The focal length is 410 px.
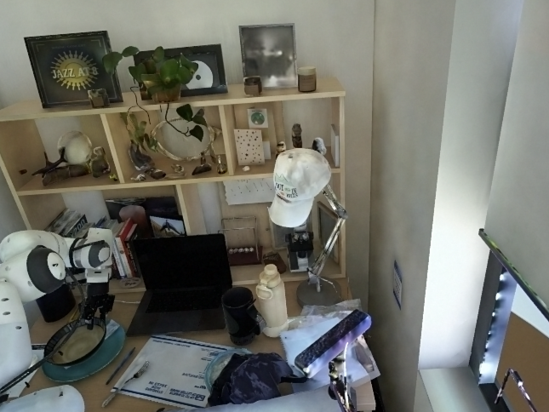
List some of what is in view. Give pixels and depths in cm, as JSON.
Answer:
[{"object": "black mug", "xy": [232, 305], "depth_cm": 141.7}, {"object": "black laptop", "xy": [197, 284], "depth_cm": 167.6}, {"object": "cream water bottle", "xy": [273, 310], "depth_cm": 135.0}, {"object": "potted plant", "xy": [166, 80], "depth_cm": 129.8}]

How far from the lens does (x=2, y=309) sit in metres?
0.84

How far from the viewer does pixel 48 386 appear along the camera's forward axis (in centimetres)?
132.8

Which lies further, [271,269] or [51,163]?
[51,163]

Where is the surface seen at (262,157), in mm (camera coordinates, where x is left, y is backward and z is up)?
(44, -1501, 179)

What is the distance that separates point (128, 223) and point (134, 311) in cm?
36.8

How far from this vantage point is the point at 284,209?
49.56 inches

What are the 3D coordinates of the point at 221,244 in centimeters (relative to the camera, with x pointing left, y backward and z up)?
(20.4, -158.2, -14.9)

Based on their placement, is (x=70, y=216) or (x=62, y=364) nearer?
(x=62, y=364)

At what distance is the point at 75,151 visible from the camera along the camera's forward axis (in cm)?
152.2

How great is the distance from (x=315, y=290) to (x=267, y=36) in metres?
0.94

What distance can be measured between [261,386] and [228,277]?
0.63 meters

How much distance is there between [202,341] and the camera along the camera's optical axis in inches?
56.29

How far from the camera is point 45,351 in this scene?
1.38m

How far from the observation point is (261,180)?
170.5 centimetres

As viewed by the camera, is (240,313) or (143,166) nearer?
(240,313)

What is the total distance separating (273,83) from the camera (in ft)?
4.60

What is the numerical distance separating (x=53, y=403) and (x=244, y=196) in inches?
42.35
